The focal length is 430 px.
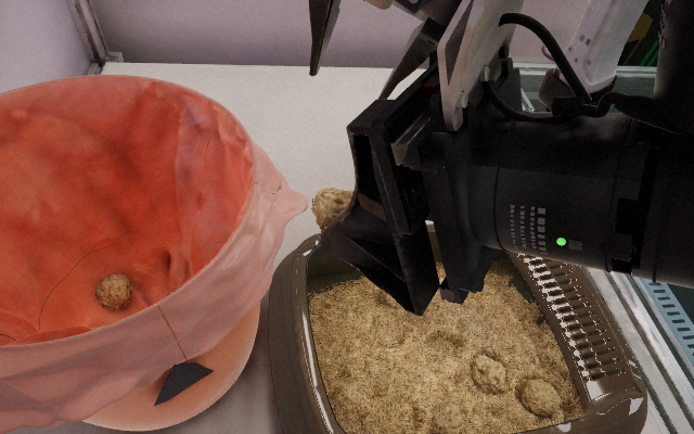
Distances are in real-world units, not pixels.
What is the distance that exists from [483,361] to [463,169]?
36.2 cm

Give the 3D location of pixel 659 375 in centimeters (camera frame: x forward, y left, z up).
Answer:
(51.0, -37.1, -18.8)

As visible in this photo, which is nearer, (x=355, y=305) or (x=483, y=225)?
(x=483, y=225)

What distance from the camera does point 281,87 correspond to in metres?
0.787

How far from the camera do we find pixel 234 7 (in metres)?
0.796

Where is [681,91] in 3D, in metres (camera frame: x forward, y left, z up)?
(0.109, -0.084, 0.032)

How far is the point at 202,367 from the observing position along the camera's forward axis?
30.7 centimetres

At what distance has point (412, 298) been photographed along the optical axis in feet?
0.650

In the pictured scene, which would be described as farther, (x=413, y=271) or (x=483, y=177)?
(x=413, y=271)

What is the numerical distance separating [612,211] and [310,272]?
406mm

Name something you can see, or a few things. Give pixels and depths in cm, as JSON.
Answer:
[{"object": "pink container", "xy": [48, 371], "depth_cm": 22.9}]

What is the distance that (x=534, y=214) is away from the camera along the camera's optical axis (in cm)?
15.0

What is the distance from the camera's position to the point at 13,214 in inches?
14.04

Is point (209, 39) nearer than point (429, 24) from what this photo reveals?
No

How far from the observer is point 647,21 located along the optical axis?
1508 mm

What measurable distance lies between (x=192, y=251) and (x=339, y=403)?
0.222 meters

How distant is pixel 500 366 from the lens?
17.97 inches
